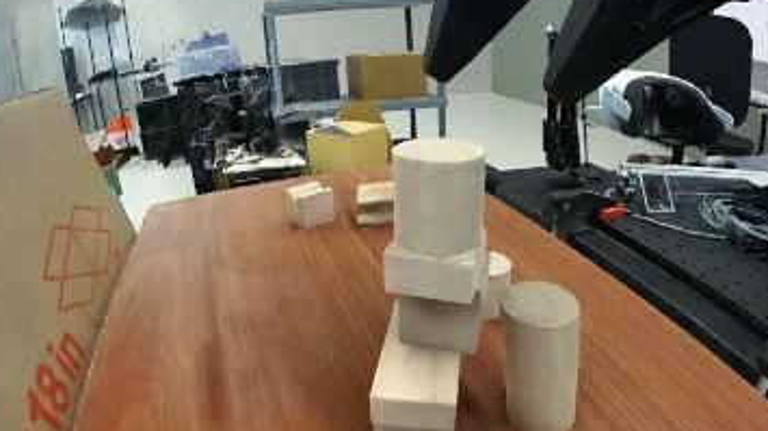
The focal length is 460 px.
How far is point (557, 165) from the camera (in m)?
0.60
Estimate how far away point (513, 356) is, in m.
0.16
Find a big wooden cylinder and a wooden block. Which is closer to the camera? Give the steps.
Big wooden cylinder: at (539, 408), depth ≈ 16.5 cm
Wooden block: at (442, 271), depth ≈ 13.9 cm
Depths: 13.9 < 16.5
Answer: wooden block
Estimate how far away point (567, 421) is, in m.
0.17
